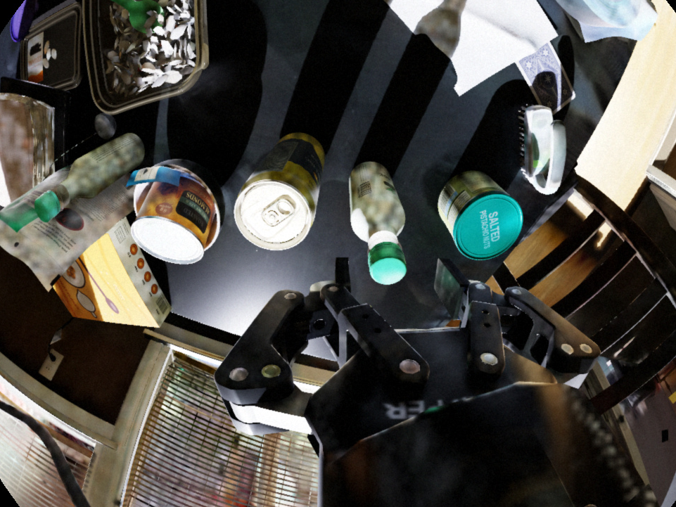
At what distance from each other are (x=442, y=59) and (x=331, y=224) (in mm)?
237

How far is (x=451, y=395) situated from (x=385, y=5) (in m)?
0.314

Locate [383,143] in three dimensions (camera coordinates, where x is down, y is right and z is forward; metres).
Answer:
(-0.121, 0.049, 0.293)

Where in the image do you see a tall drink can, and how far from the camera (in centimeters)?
(276, 185), 17.5 centimeters

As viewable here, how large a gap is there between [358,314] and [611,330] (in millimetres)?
705

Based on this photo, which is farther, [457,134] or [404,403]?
[457,134]

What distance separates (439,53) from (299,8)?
0.488 ft

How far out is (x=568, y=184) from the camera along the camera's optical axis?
58.9cm

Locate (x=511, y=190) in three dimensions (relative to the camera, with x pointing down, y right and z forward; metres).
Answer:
(-0.083, 0.228, 0.318)

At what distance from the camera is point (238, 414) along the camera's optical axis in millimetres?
75

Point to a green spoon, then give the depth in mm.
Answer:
[140,10], 153 mm

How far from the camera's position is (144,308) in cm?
38.8

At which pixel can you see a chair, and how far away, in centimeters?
(570, 245), 56.9 centimeters

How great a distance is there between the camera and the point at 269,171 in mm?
178

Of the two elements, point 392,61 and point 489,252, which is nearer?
point 392,61

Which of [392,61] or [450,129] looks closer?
[392,61]

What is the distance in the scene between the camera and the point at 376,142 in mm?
292

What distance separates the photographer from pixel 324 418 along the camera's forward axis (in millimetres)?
64

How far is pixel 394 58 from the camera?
0.236 meters

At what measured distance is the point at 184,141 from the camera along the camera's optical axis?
286 mm
